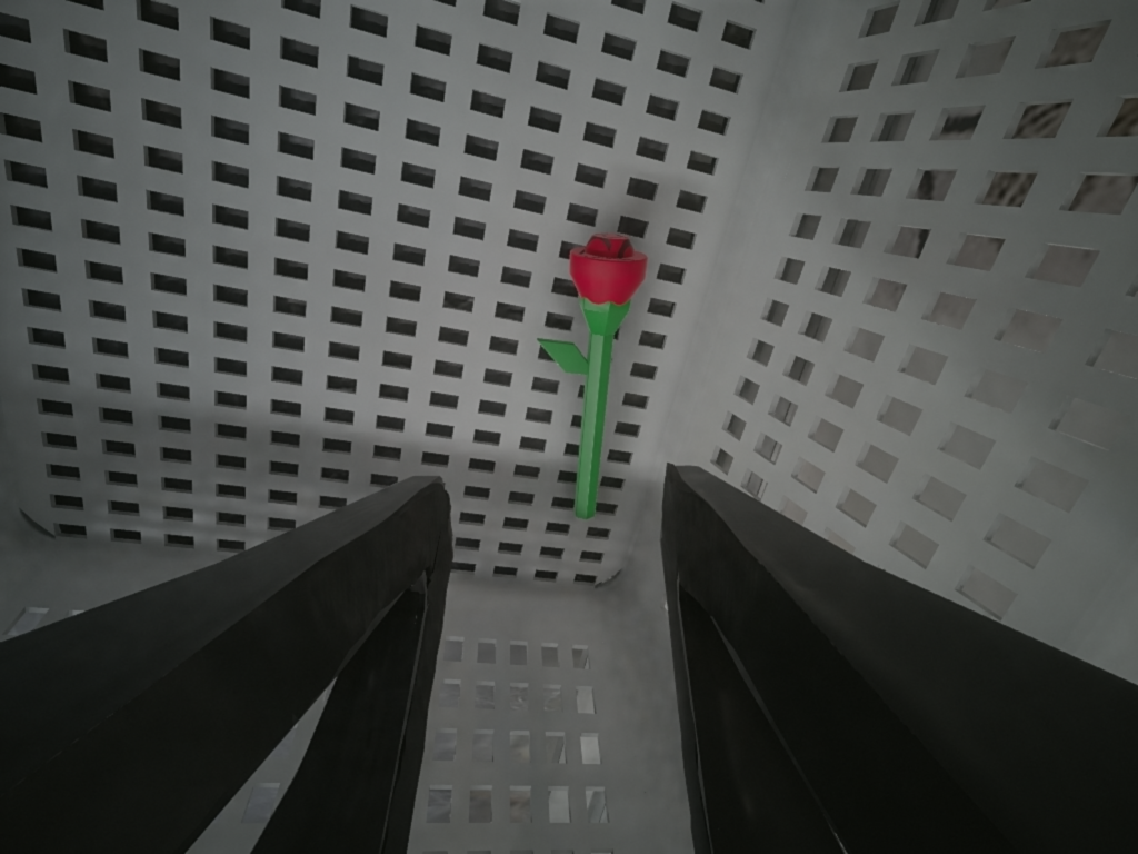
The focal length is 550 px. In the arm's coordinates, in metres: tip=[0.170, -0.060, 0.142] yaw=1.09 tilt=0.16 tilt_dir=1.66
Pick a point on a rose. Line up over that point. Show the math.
Rose: at (614, 282)
Going straight down, the gripper lands at: (518, 352)
Offset right in the picture: about 0.021 m
Offset up in the picture: about 0.022 m
Picture right, in the arm's axes = (cos(yaw), sin(yaw)) = (cos(1.09), sin(1.09)) = (0.462, 0.887)
Picture up, in the arm's axes = (-sin(yaw), cos(yaw)) = (-0.887, 0.462)
Move = offset right * picture right + offset up * picture up = 0.021 * (0.462, 0.887) + 0.022 * (-0.887, 0.462) = (-0.010, 0.029) m
New position = tip + move = (0.170, -0.060) + (-0.010, 0.029) = (0.160, -0.031) m
Length of the move = sqrt((-0.010)^2 + 0.029^2) = 0.031 m
Lined up already (within 0.02 m)? 0.031 >= 0.02, so no
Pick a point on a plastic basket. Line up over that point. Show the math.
Plastic basket: at (624, 656)
Going straight down, the gripper lands at: (518, 352)
Offset right in the picture: about 0.029 m
Offset up in the picture: about -0.097 m
Picture right, in the arm's axes = (cos(yaw), sin(yaw)) = (cos(1.09), sin(1.09)) = (0.462, 0.887)
Picture up, in the arm's axes = (-sin(yaw), cos(yaw)) = (-0.887, 0.462)
Move = offset right * picture right + offset up * picture up = 0.029 * (0.462, 0.887) + (-0.097) * (-0.887, 0.462) = (0.099, -0.019) m
New position = tip + move = (0.170, -0.060) + (0.099, -0.019) = (0.269, -0.079) m
Length of the move = sqrt(0.099^2 + (-0.019)^2) = 0.101 m
Lined up already (within 0.02 m)? 0.101 >= 0.02, so no
